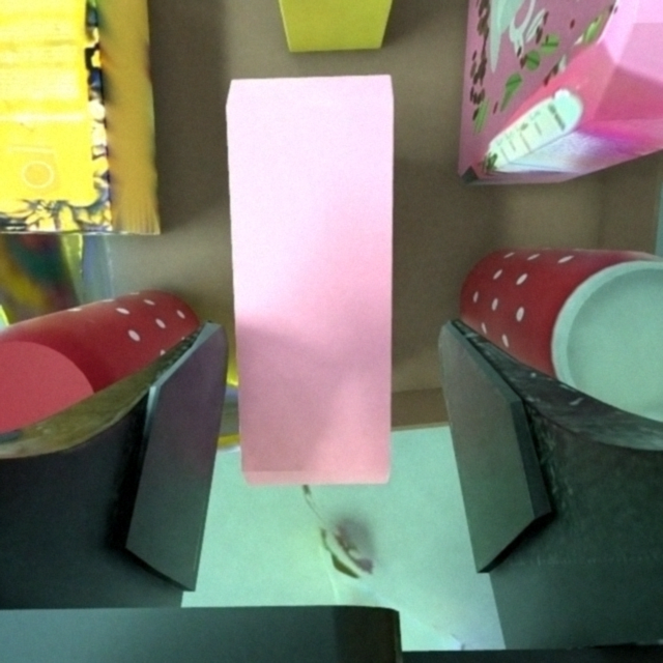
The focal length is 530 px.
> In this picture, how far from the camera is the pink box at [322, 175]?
Approximately 144 mm.
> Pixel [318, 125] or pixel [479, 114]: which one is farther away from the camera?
It would be pixel [479, 114].
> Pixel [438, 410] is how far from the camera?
Somewhere near 283 mm.
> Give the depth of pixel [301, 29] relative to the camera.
It's about 245 mm away.
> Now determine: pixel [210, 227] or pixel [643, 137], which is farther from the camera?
My answer is pixel [210, 227].
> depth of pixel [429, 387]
Close to 304 mm.
